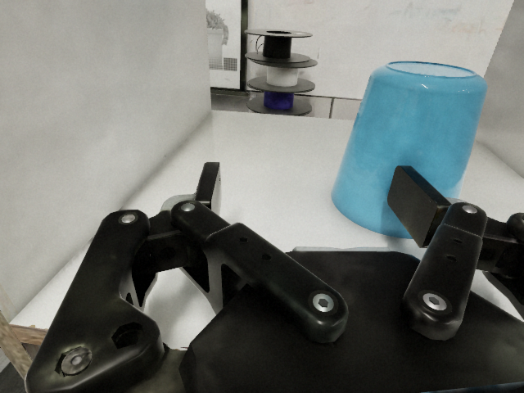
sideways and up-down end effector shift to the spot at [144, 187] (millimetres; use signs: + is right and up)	-102, -35
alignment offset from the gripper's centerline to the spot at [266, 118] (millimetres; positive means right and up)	-9, -34
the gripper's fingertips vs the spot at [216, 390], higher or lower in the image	higher
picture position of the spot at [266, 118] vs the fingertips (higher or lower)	higher
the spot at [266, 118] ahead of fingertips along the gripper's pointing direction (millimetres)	199
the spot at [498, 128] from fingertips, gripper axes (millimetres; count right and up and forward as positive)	+198, -21, +119
